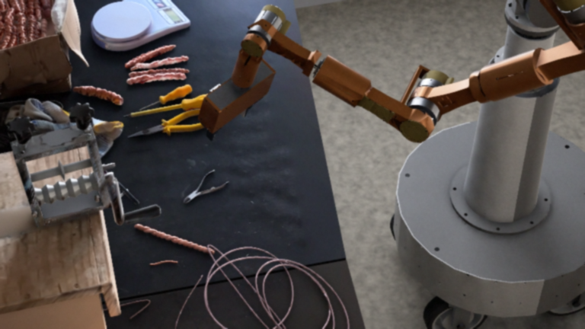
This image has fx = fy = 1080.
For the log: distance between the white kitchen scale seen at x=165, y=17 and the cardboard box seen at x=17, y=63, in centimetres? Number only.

40

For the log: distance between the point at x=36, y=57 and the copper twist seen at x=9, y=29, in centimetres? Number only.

9

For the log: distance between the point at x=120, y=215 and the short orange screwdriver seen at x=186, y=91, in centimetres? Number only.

61

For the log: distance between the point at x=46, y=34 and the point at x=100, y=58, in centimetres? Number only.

16

